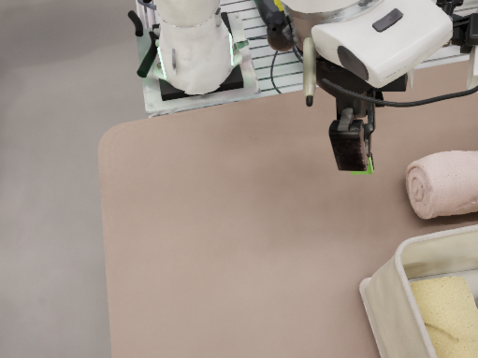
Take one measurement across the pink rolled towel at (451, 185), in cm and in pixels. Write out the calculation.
Actual size ≈ 8.2 cm
Edge pixels: (447, 151), (455, 213)
Apparent size = √((455 − 447)² + (213 − 151)²) = 63 px
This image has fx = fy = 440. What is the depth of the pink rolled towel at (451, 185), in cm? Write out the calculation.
Distance from the camera = focal length × actual size / apparent size = 440 × 8.2 / 63 = 57.3 cm
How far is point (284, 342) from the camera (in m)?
0.558
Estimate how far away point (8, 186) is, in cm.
176.4
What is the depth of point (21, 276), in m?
1.584
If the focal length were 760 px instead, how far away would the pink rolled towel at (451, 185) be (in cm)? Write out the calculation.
Distance from the camera = focal length × actual size / apparent size = 760 × 8.2 / 63 = 98.9 cm
